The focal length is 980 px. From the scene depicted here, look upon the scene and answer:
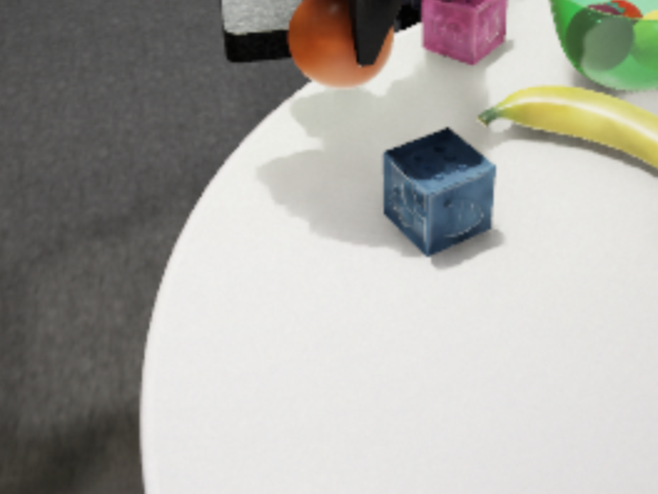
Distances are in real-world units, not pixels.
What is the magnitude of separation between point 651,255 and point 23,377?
1.615 metres

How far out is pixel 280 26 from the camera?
3.391ft

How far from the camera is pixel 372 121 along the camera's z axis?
2.521 ft

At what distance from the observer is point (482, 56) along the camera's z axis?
32.59 inches

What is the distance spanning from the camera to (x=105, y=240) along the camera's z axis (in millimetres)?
2311

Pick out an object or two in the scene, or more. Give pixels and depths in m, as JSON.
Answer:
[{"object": "blue cube", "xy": [442, 178], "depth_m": 0.625}, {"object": "yellow banana", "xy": [624, 125], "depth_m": 0.699}, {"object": "green bowl", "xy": [651, 61], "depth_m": 0.729}]

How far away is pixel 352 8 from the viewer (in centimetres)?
60.7

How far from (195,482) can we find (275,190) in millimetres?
246

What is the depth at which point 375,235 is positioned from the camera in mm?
666

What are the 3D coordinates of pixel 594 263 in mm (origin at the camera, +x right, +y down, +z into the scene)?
(171, 9, 637)

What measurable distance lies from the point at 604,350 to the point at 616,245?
0.094 m

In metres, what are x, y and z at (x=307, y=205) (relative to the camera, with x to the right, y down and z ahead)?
(-0.015, -0.030, 0.693)

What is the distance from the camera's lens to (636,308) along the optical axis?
0.606 metres

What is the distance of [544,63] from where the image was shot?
821 millimetres
